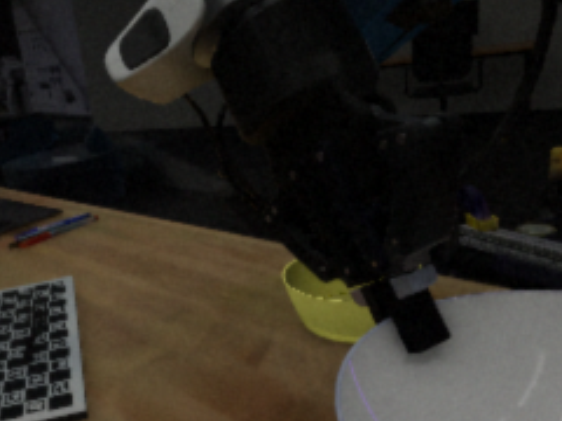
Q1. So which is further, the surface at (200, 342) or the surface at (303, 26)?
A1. the surface at (200, 342)

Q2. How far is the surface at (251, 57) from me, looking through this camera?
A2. 27.5 centimeters

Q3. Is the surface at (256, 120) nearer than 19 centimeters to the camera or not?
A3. no

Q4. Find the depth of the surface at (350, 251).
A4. 29.6 centimeters

